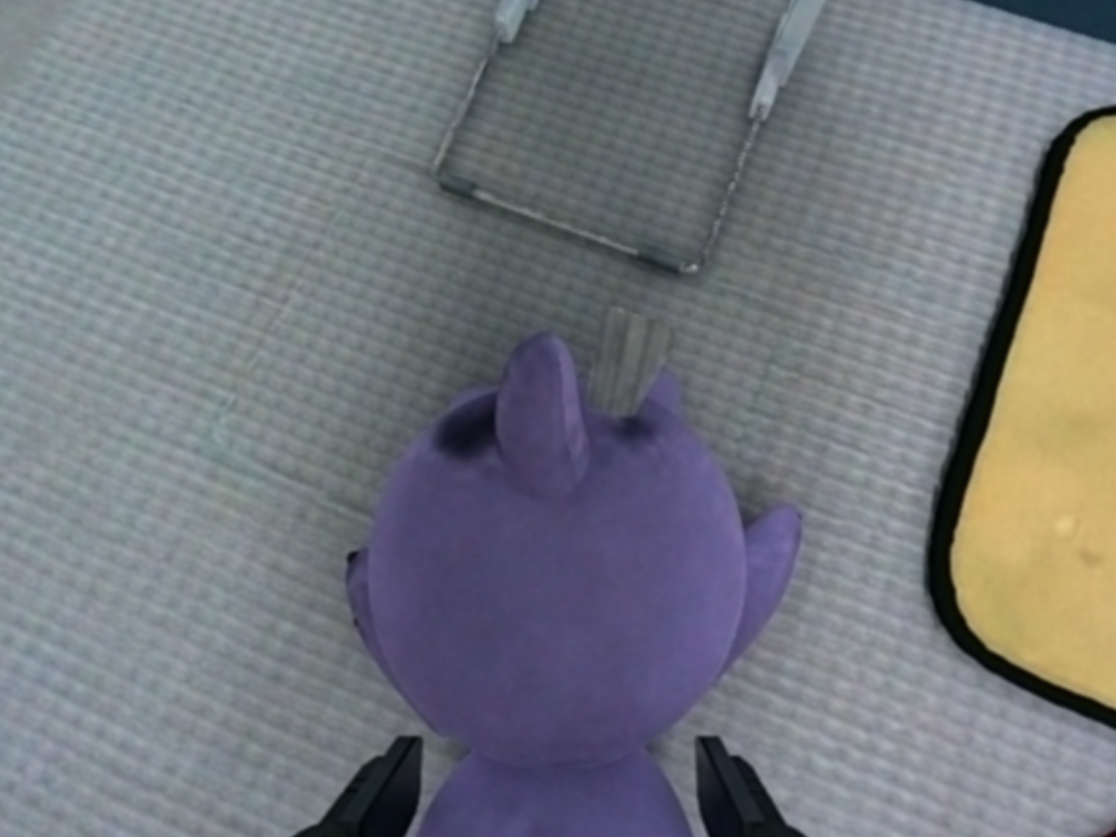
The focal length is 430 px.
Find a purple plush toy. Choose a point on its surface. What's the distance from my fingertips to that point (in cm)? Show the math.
Where the fingertips would meet: at (559, 754), depth ~ 14.1 cm
Purple plush toy: at (614, 548), depth ~ 10.8 cm
Forward = object depth - fingertip depth = 10.8 - 14.1 = -3.3 cm
Right of the fingertips ~ 1.5 cm
Down from the fingertips ~ -7.7 cm
Straight-line distance = sqrt(forward**2 + right**2 + down**2) = sqrt((-3.3)**2 + 1.5**2 + (-7.7)**2) = 8.5 cm
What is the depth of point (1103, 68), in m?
0.229
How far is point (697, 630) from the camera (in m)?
0.114
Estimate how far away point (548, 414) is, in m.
0.101
